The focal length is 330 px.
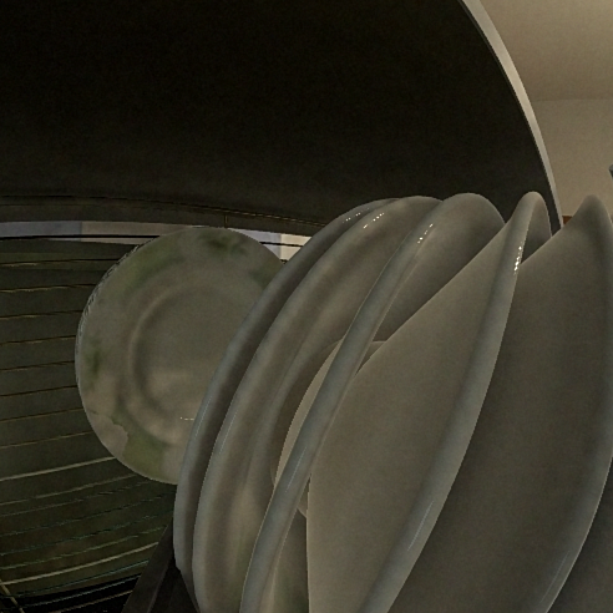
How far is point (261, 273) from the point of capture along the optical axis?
265mm

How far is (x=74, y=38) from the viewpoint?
1.73 inches

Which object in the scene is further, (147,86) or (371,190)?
(371,190)

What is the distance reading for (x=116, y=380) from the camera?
188 mm

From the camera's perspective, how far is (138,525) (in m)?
0.309

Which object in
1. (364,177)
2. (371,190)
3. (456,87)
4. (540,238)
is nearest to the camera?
(456,87)

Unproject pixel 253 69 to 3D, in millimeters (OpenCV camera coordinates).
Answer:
(-14, -64, 73)

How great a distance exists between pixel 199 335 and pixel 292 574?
0.659 ft

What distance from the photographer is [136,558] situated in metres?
0.294

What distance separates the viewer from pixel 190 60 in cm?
6.5

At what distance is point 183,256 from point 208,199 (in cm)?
5.2

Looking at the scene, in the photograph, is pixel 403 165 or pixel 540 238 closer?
pixel 540 238

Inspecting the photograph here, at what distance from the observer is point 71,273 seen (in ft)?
0.844

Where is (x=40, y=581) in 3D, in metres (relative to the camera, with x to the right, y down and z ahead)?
(-0.316, 0.323, 0.197)

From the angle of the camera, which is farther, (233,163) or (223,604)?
(233,163)

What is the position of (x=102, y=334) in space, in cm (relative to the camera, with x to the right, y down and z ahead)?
(-12.7, 1.6, 17.8)

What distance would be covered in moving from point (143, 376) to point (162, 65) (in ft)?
0.701

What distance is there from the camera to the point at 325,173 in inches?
6.83

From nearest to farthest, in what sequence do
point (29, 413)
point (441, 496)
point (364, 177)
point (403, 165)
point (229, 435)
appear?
point (441, 496) → point (229, 435) → point (403, 165) → point (364, 177) → point (29, 413)

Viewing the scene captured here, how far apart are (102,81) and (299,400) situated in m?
0.123

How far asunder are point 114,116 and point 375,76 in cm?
8.7

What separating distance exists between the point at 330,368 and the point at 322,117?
9.6cm

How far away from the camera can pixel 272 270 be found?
27.0cm
